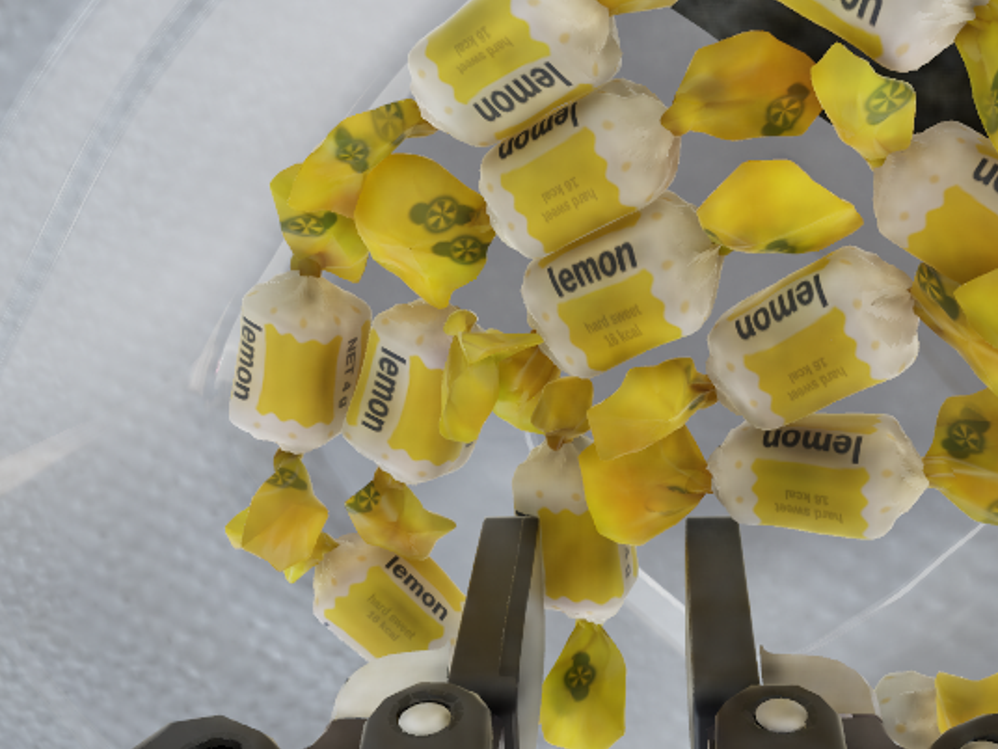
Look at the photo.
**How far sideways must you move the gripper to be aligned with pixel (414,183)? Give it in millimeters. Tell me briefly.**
About 24 millimeters to the left, I think.

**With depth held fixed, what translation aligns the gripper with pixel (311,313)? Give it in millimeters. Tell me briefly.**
That's 38 millimeters to the left and 34 millimeters up.

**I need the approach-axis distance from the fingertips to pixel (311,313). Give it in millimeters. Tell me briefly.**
9 millimeters more.

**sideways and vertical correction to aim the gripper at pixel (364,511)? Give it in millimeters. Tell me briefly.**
Needs 34 millimeters to the left and 5 millimeters up to point at pixel (364,511).

